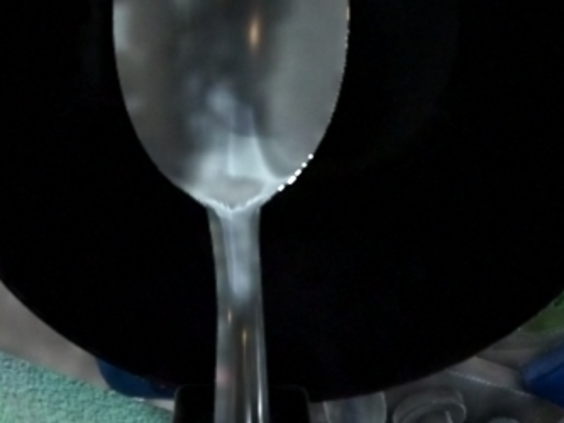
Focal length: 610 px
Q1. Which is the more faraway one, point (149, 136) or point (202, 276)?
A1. Point (202, 276) is farther.

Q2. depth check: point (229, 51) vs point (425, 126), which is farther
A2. That's point (425, 126).

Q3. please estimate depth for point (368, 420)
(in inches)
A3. 9.9 inches from the camera.

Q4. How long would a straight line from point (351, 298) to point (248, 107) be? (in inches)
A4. Just about 4.5 inches.

